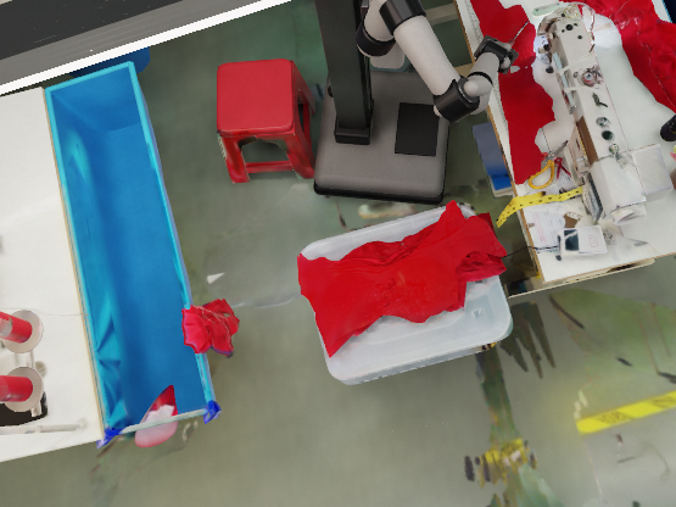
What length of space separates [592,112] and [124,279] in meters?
1.489

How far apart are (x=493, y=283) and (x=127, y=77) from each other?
4.238ft

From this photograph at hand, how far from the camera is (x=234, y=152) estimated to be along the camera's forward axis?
271.9 centimetres

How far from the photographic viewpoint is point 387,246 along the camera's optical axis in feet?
7.289

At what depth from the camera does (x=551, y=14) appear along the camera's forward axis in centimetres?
194.8

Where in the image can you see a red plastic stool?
[260,100]

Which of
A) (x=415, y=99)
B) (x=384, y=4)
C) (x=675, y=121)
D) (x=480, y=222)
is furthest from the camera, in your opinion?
(x=415, y=99)

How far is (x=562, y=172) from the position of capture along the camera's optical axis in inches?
83.12

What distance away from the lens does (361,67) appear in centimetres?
223.6

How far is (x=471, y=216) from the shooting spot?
86.66 inches

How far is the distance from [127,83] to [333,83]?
2.177 feet

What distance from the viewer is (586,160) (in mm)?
1960

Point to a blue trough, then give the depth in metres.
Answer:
(144, 316), 2.449 metres

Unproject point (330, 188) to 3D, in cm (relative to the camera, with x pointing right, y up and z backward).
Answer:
(-2.8, 24.3, -282.8)

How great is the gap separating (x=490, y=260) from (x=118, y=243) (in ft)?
3.903

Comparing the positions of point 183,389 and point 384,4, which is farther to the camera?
point 183,389

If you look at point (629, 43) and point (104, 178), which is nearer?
point (629, 43)

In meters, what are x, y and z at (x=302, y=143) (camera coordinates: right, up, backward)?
(-0.127, 0.395, -2.706)

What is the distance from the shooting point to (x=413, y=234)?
7.304 ft

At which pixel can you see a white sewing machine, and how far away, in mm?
(609,187), 1887 mm
